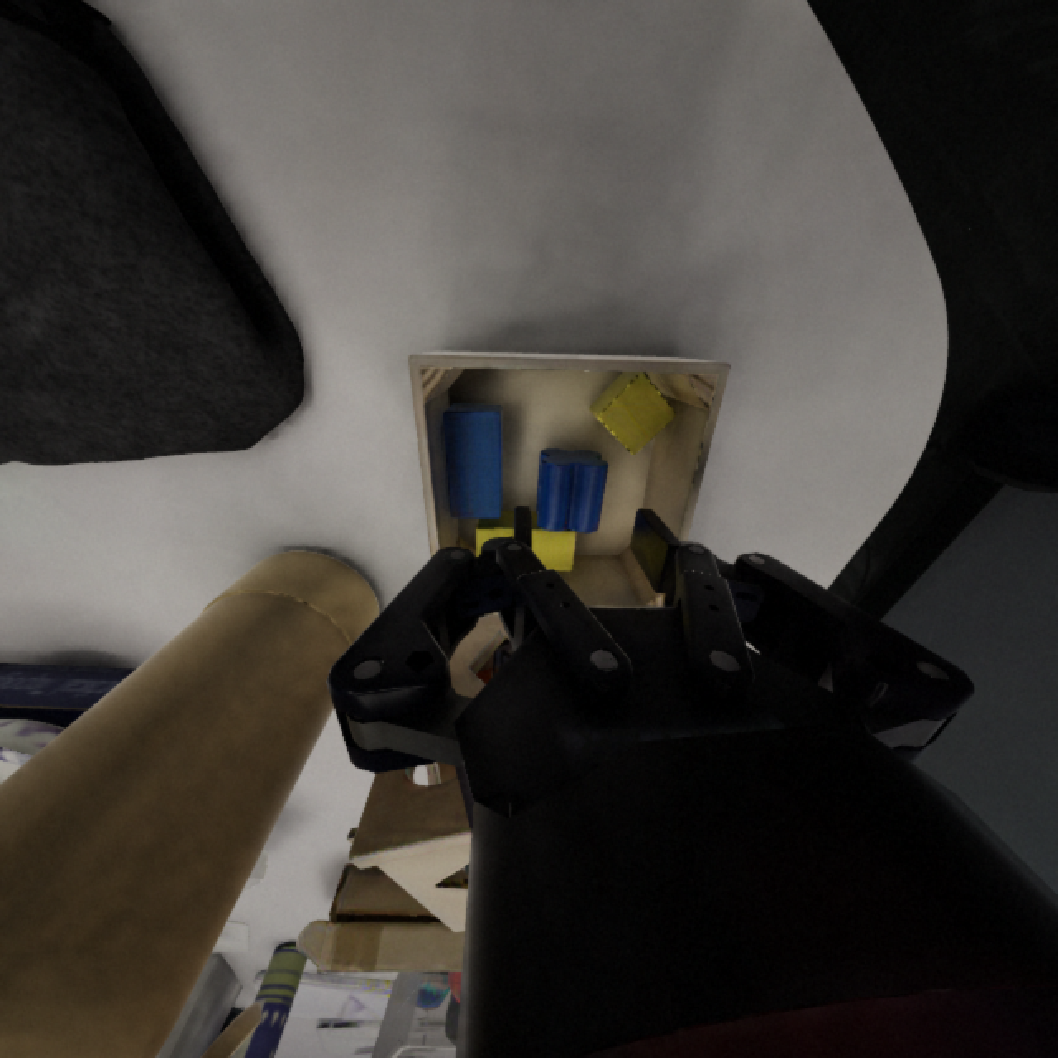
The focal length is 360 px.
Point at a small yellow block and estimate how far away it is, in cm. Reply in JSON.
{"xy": [640, 404], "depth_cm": 18.4}
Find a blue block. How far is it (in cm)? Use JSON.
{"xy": [470, 422], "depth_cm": 18.6}
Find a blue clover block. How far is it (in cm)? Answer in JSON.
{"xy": [569, 488], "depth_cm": 19.9}
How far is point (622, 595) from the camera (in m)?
0.215
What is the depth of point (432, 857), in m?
0.187
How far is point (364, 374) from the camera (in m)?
0.204
